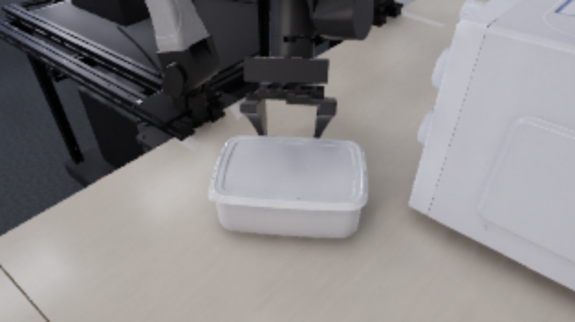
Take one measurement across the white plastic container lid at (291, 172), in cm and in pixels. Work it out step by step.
Real size: about 19.0 cm
Opposite edges: (214, 169), (367, 176)
Apparent size = sqrt((367 - 214)^2 + (176 - 169)^2) = 153 px
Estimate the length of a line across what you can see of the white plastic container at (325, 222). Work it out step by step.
Real size: about 16.9 cm
Opposite edges: (220, 218), (356, 224)
Apparent size = sqrt((356 - 220)^2 + (224 - 218)^2) = 136 px
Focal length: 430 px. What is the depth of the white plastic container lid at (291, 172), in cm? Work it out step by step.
Depth = focal length * real size / apparent size = 430 * 19.0 / 153 = 53.4 cm
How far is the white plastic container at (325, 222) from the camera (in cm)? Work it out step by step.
Depth = focal length * real size / apparent size = 430 * 16.9 / 136 = 53.4 cm
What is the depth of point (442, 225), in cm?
55.0
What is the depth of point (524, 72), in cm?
37.4
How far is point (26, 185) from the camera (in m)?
1.808
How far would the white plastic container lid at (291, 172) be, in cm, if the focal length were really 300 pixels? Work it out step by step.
Depth = focal length * real size / apparent size = 300 * 19.0 / 153 = 37.3 cm
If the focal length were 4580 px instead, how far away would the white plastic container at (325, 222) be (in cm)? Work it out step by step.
Depth = focal length * real size / apparent size = 4580 * 16.9 / 136 = 569.1 cm
